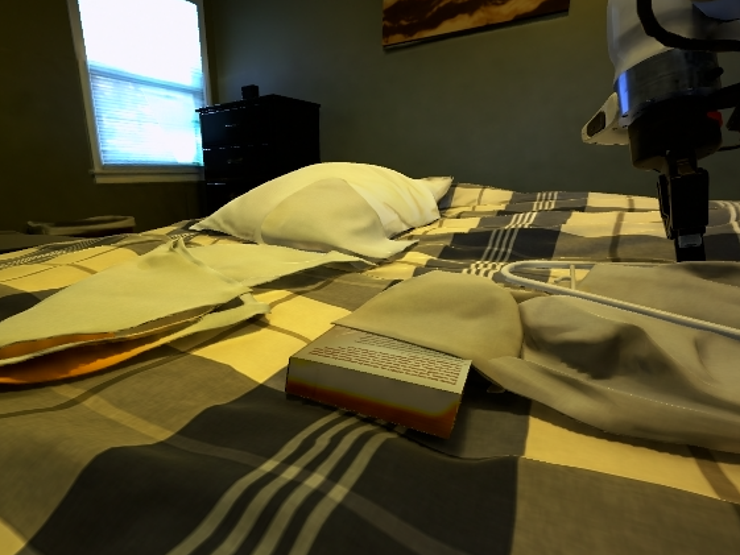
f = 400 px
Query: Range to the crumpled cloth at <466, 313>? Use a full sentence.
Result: Looking through the camera, the crumpled cloth at <466, 313> is about 31.5 cm away.
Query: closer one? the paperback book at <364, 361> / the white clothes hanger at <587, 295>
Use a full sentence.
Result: Comparing how far the paperback book at <364, 361> and the white clothes hanger at <587, 295> are from the camera, the nearer is the paperback book.
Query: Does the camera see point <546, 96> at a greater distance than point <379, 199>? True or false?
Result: True
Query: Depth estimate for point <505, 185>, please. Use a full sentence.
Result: Measured from the camera, point <505, 185> is 225.8 cm away.
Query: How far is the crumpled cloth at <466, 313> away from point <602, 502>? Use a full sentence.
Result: The 3D distance between the crumpled cloth at <466, 313> and point <602, 502> comes to 15.5 cm.
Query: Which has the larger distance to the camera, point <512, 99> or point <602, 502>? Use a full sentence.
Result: Of the pair point <512, 99> and point <602, 502>, the one farther out is point <512, 99>.
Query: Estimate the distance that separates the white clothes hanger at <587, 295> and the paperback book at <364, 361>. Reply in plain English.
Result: Straight-line distance, the white clothes hanger at <587, 295> to the paperback book at <364, 361>: 19.5 cm.
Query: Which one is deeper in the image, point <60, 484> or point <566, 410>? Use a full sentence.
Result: Measured from the camera, the farther of point <566, 410> and point <60, 484> is point <566, 410>.
